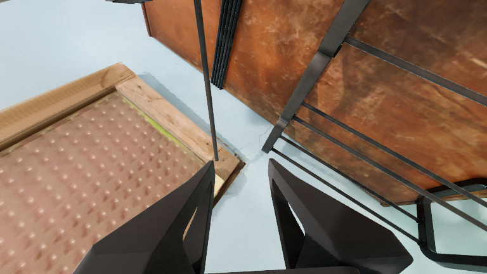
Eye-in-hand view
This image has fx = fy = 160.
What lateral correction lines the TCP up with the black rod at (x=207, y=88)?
55 millimeters left

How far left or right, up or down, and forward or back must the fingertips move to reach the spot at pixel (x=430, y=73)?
284 millimeters right, 39 millimeters up, 147 millimeters forward

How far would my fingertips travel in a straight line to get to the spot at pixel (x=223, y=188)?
roughly 372 millimeters

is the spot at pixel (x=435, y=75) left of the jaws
no

